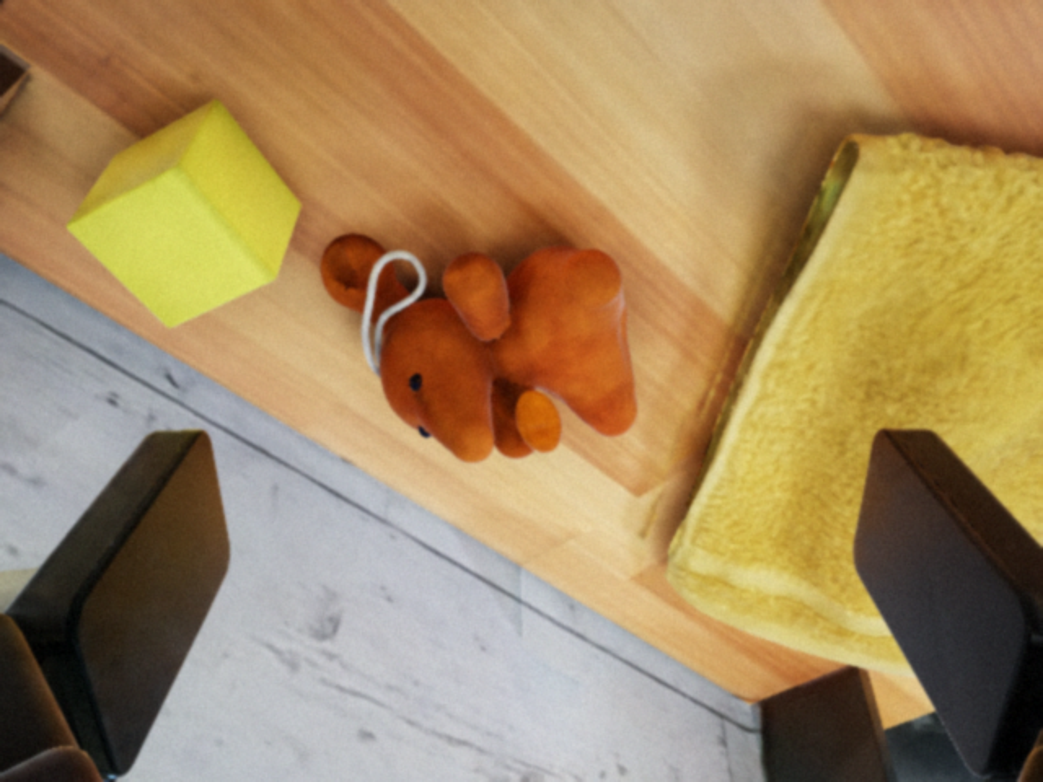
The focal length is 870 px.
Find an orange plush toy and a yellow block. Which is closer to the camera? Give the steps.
Orange plush toy: pixel (546, 308), depth ~ 18.9 cm
Yellow block: pixel (157, 202), depth ~ 16.7 cm
Depths: 16.7 < 18.9
Answer: yellow block
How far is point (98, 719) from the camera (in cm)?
8.2
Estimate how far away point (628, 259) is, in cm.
21.2
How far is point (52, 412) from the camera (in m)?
0.199
